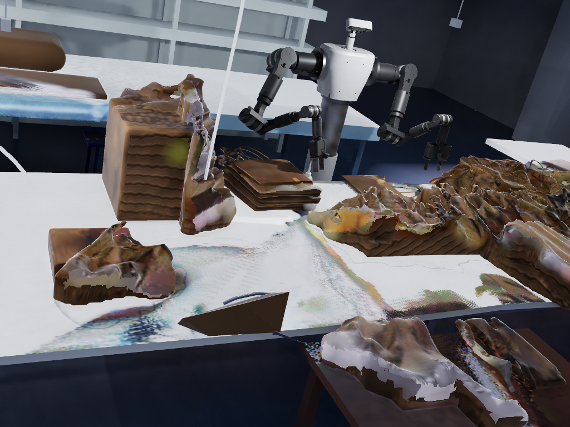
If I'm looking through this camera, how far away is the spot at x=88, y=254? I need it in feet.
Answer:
6.5
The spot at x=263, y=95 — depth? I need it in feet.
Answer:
10.3
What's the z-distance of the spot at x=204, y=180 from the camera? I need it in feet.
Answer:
8.1
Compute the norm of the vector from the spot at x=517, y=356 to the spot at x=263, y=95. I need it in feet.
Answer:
5.8
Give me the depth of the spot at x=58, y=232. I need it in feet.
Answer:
7.0
